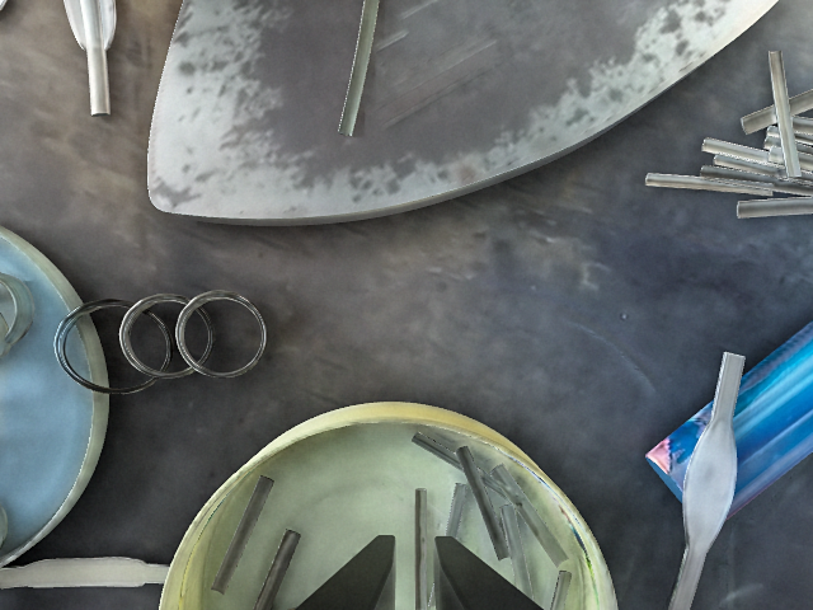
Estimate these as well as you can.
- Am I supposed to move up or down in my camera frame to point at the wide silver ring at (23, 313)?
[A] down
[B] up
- [B] up
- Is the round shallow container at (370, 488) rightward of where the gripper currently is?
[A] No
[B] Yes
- [A] No
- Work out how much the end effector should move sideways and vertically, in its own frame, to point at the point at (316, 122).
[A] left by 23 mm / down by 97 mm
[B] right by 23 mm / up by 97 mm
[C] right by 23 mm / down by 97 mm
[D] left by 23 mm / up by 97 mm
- [D] left by 23 mm / up by 97 mm
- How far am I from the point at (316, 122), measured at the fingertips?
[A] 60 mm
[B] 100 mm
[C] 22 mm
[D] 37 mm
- [B] 100 mm
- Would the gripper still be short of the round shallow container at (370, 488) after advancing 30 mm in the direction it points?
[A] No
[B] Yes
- [A] No
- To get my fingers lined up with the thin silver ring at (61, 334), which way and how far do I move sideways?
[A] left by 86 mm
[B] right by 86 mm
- [A] left by 86 mm
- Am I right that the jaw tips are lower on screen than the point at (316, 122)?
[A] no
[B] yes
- [B] yes
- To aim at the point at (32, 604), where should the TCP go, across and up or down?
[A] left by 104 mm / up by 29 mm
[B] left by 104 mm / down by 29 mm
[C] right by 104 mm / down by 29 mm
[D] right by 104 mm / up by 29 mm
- [B] left by 104 mm / down by 29 mm
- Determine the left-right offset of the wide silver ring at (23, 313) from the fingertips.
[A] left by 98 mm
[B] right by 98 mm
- [A] left by 98 mm
